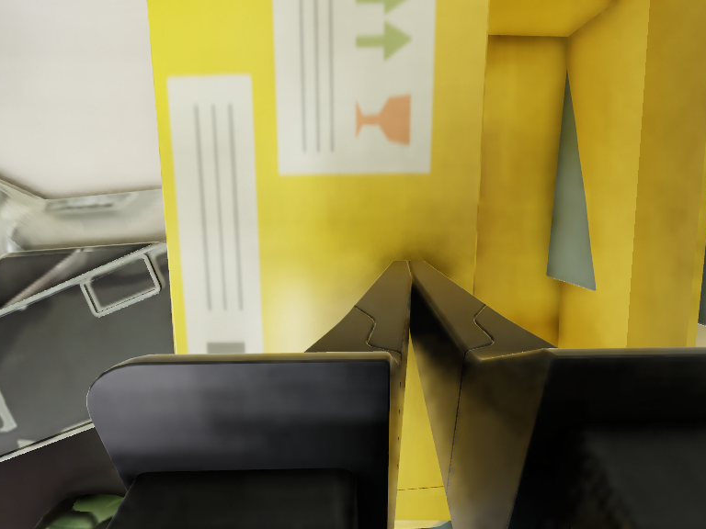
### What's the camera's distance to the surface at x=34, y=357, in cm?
About 19.9 centimeters

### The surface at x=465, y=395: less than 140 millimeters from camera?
Yes

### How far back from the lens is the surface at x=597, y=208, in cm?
About 15.9 centimeters

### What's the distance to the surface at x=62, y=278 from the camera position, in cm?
About 19.9 centimeters

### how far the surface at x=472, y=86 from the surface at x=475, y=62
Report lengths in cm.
About 0.6 centimeters

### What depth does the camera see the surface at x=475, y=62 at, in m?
About 0.101 meters

